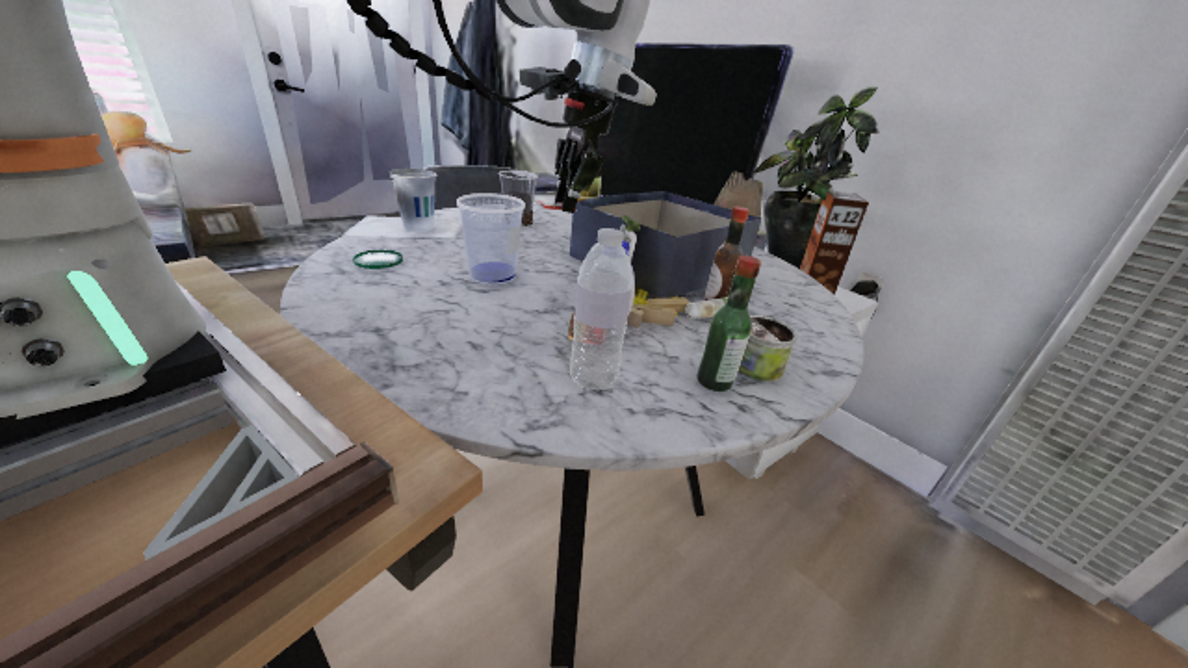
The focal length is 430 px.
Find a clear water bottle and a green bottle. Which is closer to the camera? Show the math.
Clear water bottle: at (594, 294), depth ~ 47.2 cm
Green bottle: at (721, 360), depth ~ 53.7 cm
Depths: 47.2 < 53.7
Closer: clear water bottle
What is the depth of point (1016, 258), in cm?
113.5
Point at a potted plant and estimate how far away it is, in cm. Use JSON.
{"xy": [800, 206], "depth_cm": 113.4}
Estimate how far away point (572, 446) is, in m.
0.455
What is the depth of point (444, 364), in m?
0.558
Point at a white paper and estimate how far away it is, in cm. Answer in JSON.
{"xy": [375, 229], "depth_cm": 97.3}
